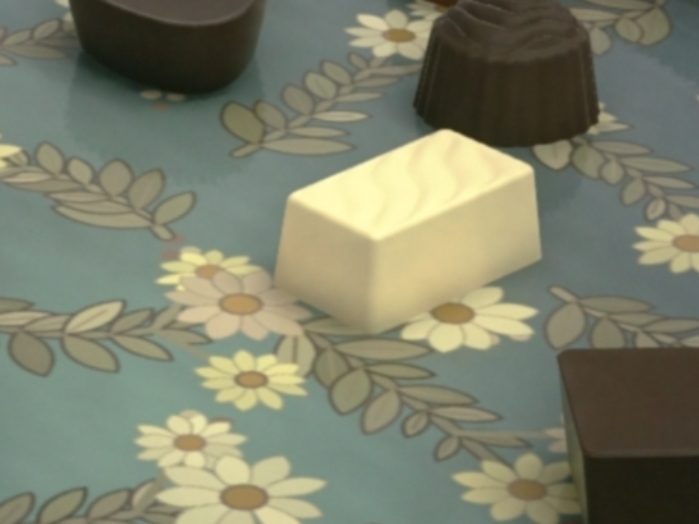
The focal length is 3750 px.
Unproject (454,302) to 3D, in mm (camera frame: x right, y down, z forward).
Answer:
(15, 6, 531)

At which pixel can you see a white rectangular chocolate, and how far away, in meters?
(378, 226), 0.519 meters

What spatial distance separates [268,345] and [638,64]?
0.378 feet

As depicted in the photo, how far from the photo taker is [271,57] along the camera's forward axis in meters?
0.602

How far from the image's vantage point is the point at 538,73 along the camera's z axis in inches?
22.59

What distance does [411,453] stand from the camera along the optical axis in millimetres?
494

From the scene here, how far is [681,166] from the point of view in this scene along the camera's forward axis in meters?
0.573

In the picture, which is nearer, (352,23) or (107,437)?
(107,437)

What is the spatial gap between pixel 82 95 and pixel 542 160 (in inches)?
2.89

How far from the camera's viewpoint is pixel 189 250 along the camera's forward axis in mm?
541

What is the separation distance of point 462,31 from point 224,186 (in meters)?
0.047

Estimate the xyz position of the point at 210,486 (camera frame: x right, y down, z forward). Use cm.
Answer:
(-1.8, 2.9, 48.4)

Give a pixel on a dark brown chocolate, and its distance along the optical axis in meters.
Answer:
(134,15), 0.581 meters

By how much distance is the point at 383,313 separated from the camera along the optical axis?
521 mm

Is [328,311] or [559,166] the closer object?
[328,311]

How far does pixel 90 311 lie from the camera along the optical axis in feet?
1.720

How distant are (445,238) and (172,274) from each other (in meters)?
0.040

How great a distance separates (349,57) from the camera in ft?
1.980

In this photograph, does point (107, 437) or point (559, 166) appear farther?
point (559, 166)
